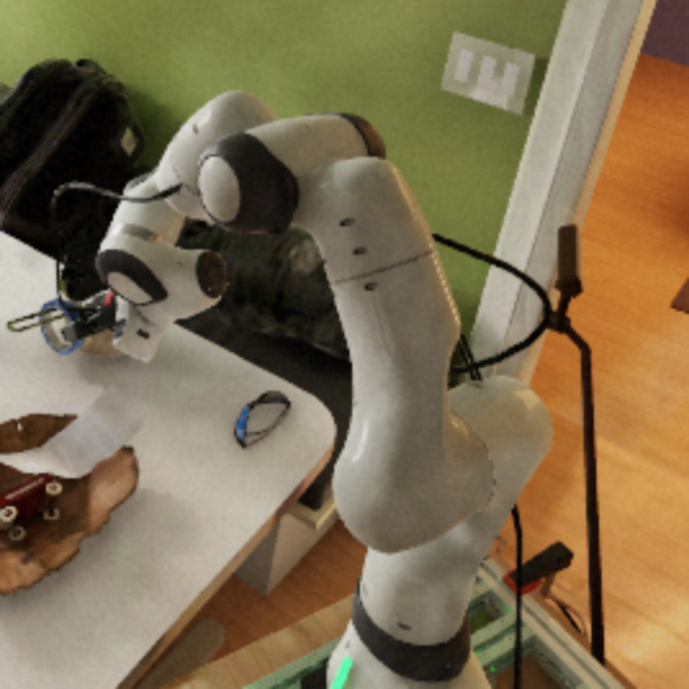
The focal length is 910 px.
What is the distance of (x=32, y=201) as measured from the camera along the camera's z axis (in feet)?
6.470

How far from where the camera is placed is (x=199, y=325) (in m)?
2.053

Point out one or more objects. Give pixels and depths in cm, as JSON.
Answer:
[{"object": "white paper", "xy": [109, 410], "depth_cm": 134.7}, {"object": "toy cart", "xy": [16, 505], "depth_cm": 122.2}]

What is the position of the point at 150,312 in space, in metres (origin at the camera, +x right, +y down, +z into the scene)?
(-0.282, -0.049, 1.309)

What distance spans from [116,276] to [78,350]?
394 millimetres

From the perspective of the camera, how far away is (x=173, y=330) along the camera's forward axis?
5.477ft

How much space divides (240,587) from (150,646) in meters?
1.031

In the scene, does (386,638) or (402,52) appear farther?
(402,52)

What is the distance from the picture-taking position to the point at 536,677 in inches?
48.53

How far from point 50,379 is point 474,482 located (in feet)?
2.855

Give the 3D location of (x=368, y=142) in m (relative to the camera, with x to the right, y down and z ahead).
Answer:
(0.026, -0.217, 0.958)

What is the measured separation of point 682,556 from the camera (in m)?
2.550

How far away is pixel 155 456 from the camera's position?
4.643 feet

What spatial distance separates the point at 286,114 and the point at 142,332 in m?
0.904

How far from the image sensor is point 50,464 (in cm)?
131.7

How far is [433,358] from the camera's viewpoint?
86.6 cm
